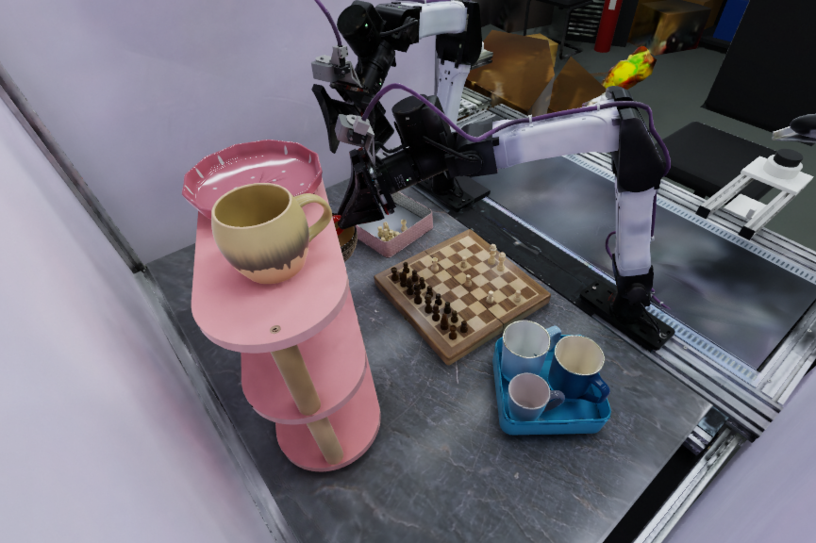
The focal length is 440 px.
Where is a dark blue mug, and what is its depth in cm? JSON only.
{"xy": [574, 383], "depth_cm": 74.9}
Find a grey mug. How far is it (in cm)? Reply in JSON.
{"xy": [525, 402], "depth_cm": 80.5}
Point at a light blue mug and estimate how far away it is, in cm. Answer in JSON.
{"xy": [525, 347], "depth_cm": 85.2}
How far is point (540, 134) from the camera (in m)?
0.641
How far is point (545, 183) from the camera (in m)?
1.297
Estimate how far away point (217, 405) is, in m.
0.832
